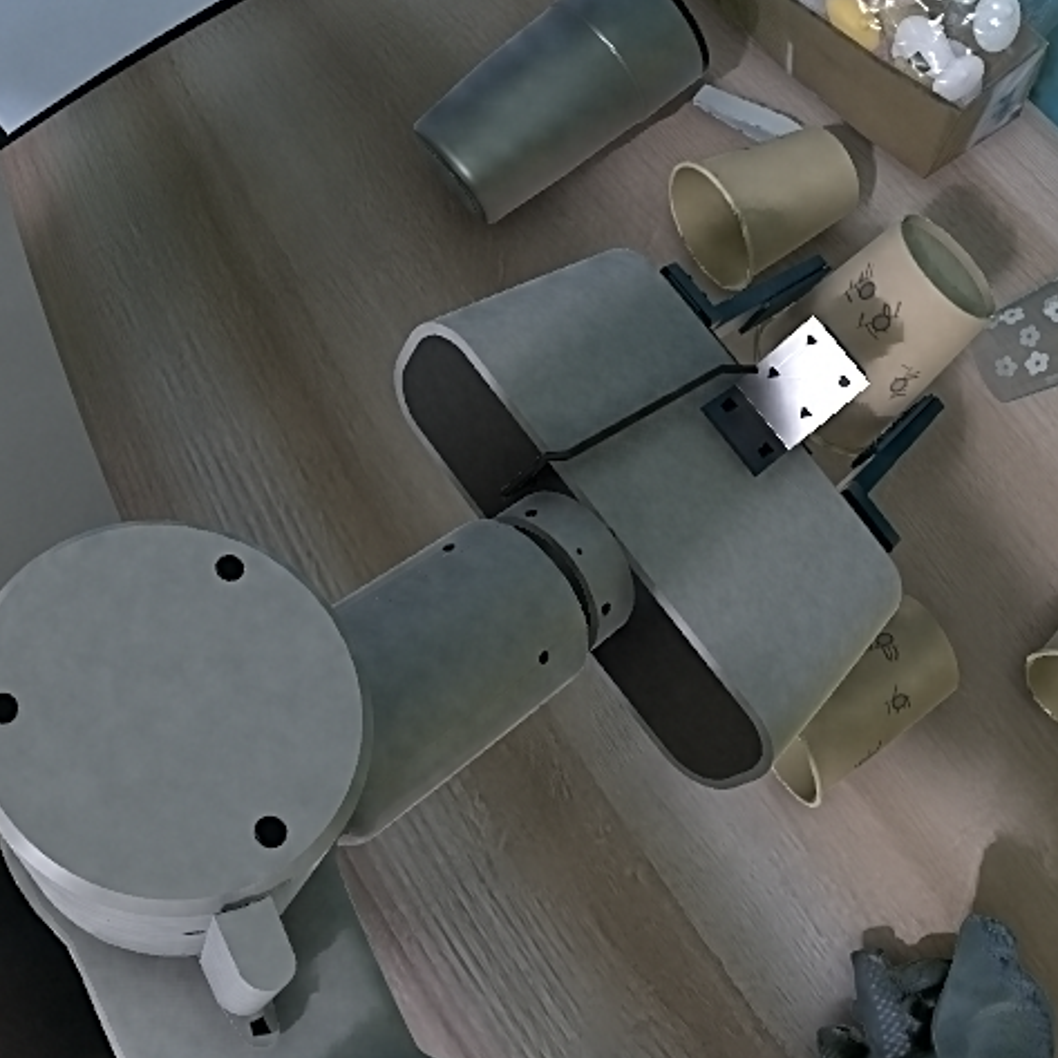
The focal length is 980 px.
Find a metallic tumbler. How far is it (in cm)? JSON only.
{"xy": [584, 61], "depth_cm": 49.6}
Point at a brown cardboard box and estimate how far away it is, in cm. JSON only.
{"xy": [822, 54], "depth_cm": 53.1}
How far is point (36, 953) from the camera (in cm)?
39.4
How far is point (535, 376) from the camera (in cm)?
27.6
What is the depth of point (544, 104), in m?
0.496
